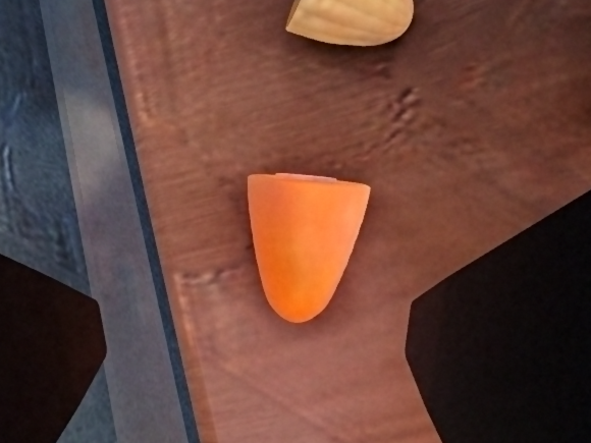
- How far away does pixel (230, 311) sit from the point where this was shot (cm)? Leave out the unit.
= 15.4
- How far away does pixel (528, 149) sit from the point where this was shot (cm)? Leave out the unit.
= 15.1
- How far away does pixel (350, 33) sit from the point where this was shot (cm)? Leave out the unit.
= 14.3
